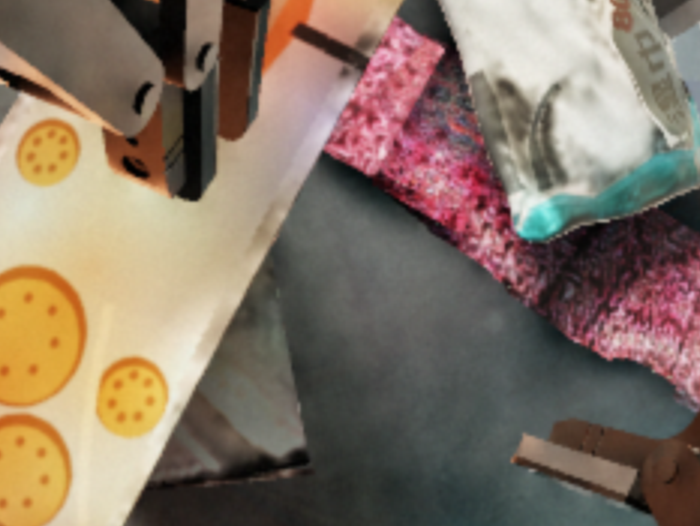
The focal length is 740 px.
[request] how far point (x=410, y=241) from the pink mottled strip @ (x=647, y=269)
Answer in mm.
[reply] Best guess: 149 mm.
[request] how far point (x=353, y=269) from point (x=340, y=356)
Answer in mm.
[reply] Best guess: 45 mm.
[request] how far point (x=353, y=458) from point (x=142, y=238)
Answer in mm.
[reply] Best guess: 207 mm.
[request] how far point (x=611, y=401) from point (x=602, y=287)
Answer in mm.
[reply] Best guess: 67 mm.
